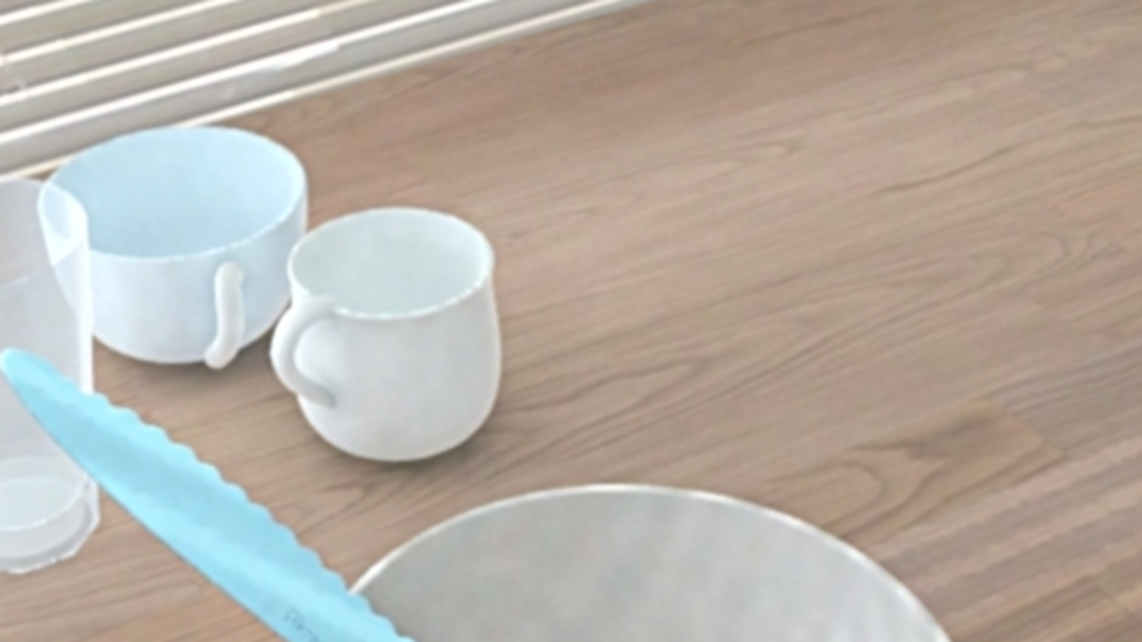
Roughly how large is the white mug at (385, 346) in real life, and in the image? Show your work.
Physical size ~ 10.6 cm
Edges: (385, 210), (385, 459)
Apparent size = 459 - 210 = 249 px
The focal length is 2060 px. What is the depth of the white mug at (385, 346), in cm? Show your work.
Depth = focal length * physical size / apparent size = 2060 * 10.6 / 249 = 87.7 cm
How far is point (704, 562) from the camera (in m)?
0.69
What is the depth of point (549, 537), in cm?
68.8
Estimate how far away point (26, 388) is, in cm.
63.5
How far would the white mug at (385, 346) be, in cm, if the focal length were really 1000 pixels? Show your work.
Depth = focal length * physical size / apparent size = 1000 * 10.6 / 249 = 42.6 cm
